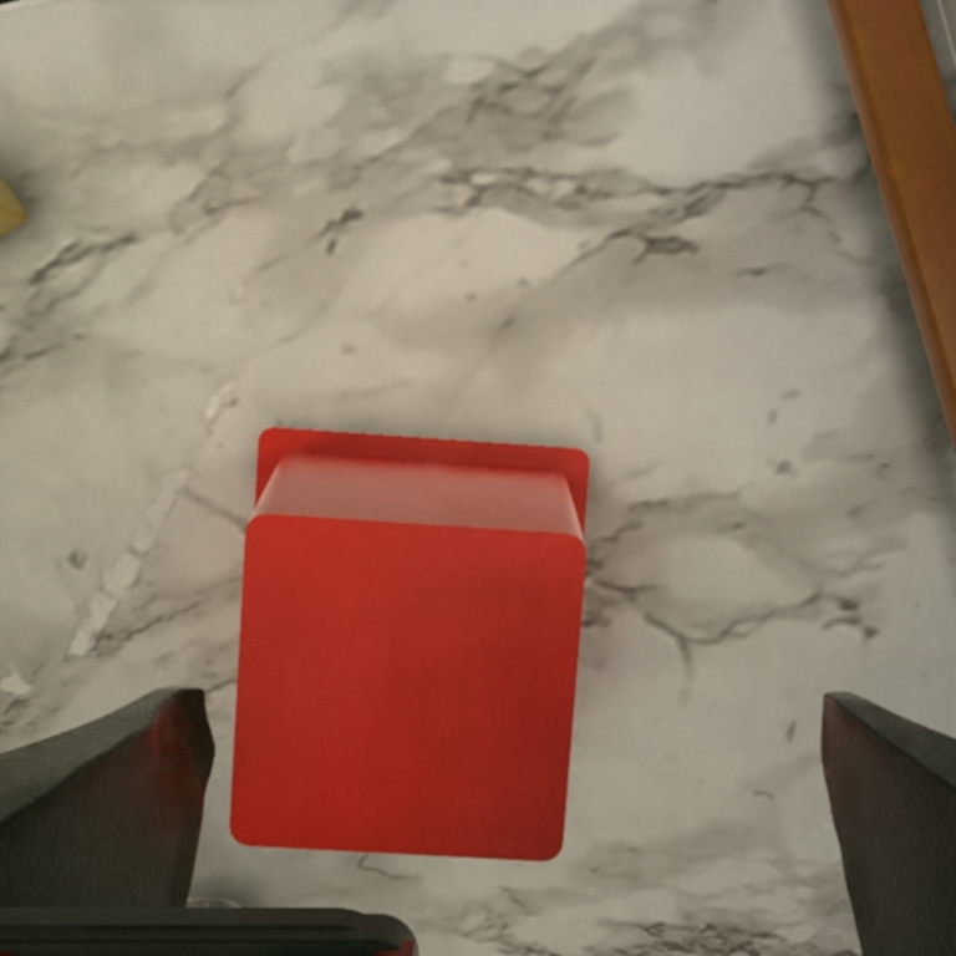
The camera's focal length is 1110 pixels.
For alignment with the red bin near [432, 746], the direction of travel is left.
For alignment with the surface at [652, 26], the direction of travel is right.
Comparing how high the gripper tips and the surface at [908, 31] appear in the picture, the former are lower.
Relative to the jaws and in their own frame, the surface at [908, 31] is 10 centimetres to the right, 15 centimetres up and 12 centimetres forward.
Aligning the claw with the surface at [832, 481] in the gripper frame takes 10 centimetres to the right and 4 centimetres up.
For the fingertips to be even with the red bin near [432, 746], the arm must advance 6 centimetres.
